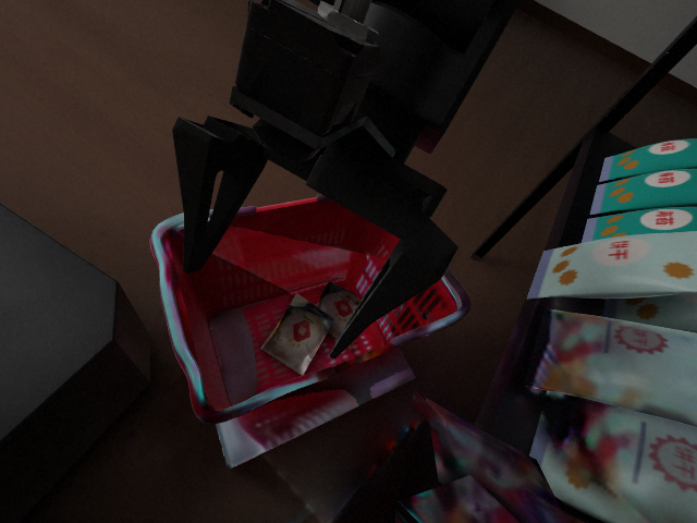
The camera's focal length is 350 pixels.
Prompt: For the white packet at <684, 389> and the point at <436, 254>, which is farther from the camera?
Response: white packet at <684, 389>

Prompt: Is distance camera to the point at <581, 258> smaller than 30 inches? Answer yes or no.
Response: yes

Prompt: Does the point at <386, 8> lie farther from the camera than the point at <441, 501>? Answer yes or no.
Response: no

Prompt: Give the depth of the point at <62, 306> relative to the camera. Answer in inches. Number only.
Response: 17.8

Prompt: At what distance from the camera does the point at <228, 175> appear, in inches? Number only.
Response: 8.0

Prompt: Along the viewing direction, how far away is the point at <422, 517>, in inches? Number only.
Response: 7.6

